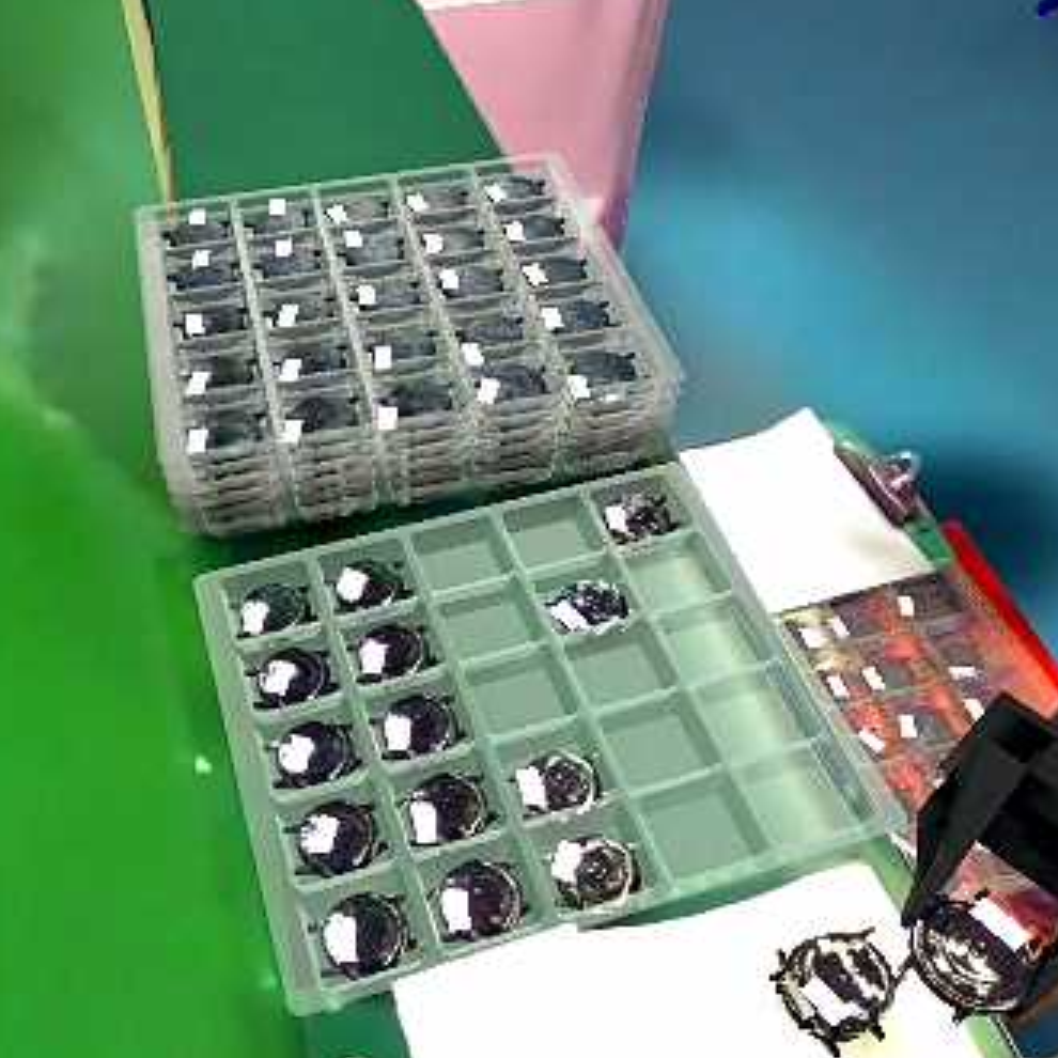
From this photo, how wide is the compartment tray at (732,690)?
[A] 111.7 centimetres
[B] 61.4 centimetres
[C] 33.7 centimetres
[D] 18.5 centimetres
C
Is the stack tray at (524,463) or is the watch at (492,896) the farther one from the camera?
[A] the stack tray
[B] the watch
A
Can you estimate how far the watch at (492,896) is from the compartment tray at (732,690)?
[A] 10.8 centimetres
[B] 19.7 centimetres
B
